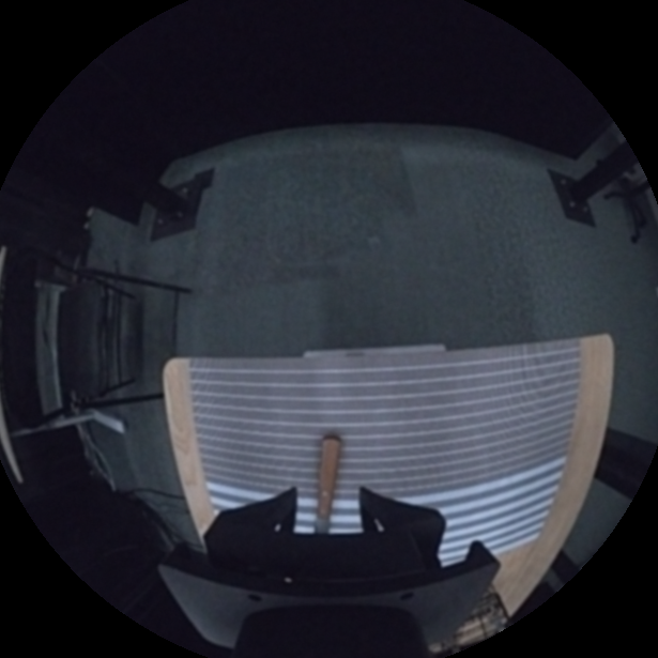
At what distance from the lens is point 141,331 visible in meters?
0.93

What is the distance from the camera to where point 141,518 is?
817 millimetres

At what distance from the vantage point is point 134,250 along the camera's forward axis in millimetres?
962

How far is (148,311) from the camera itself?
925 mm

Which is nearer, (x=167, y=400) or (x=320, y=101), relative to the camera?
(x=167, y=400)

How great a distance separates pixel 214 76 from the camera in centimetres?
39.7

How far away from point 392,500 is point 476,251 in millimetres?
928

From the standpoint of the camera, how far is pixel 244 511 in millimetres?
72

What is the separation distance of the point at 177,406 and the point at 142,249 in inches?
46.25

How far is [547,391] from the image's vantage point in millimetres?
183

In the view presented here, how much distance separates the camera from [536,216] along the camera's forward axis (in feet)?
2.39

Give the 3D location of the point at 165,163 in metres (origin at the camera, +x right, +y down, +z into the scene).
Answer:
(-0.746, -0.754, 0.746)

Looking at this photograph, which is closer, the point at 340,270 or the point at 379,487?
the point at 379,487

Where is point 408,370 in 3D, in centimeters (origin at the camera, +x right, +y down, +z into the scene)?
(7.0, 3.7, 20.6)

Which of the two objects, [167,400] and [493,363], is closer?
[493,363]

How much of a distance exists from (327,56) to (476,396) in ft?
2.82

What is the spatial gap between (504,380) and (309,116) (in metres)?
0.96
